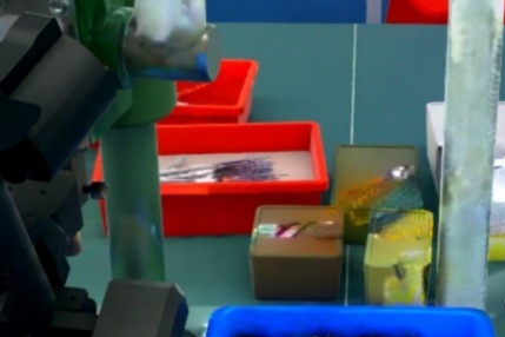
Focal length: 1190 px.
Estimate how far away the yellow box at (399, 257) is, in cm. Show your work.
Physical span ~ 5.2 cm
Edges: (365, 256), (430, 259)
Apparent span = sqrt((430 - 365)**2 + (259 - 256)**2) = 65 px
Distance = focal length * physical span / apparent span = 1190 * 5.2 / 65 = 95.2 cm
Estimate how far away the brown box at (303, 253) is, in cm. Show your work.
Physical span ~ 7.6 cm
Edges: (248, 252), (342, 254)
Apparent span = sqrt((342 - 248)**2 + (254 - 252)**2) = 94 px
Distance = focal length * physical span / apparent span = 1190 * 7.6 / 94 = 96.2 cm
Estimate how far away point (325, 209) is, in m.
1.041
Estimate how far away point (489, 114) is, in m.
0.878
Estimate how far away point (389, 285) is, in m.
0.938
